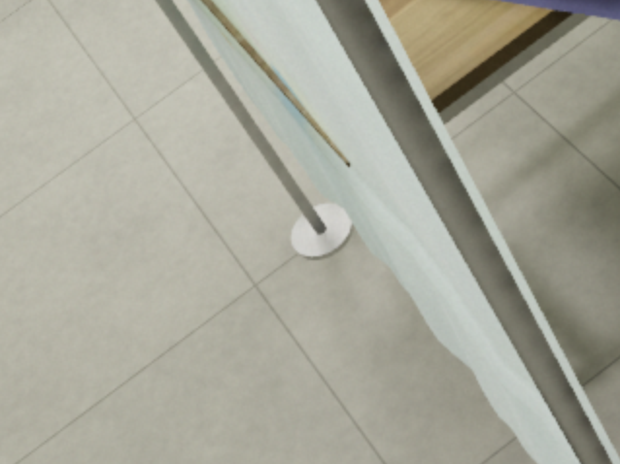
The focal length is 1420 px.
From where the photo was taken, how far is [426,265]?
1.538 metres

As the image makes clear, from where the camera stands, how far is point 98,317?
2735mm

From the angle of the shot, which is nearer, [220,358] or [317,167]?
[317,167]

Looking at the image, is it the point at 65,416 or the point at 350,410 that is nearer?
the point at 350,410

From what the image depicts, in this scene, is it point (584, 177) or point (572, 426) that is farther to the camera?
point (584, 177)

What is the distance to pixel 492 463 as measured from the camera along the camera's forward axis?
2.199m

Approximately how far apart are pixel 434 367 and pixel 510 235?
27.7 cm

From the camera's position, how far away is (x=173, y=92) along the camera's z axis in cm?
303.8

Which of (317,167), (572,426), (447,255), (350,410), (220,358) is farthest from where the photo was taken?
(220,358)

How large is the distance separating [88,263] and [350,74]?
1849 millimetres

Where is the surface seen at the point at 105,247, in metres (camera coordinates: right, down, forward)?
(-0.401, 0.031, 2.840)

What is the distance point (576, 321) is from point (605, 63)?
0.559 metres

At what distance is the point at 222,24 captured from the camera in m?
1.916

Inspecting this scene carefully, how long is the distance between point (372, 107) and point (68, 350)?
1.743 m

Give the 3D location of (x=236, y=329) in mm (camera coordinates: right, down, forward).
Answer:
(-132, 175, 2577)

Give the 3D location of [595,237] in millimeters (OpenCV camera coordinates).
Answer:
(480, 10, 2369)

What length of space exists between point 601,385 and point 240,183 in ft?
2.960

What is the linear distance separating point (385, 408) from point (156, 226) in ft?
2.317

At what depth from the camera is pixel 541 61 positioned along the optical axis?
2.659 m

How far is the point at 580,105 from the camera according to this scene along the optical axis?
2.555m

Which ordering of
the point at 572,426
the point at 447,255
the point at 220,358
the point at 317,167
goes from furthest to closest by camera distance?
the point at 220,358
the point at 317,167
the point at 447,255
the point at 572,426

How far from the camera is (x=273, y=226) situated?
105.90 inches

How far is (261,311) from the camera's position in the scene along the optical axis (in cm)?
257.7
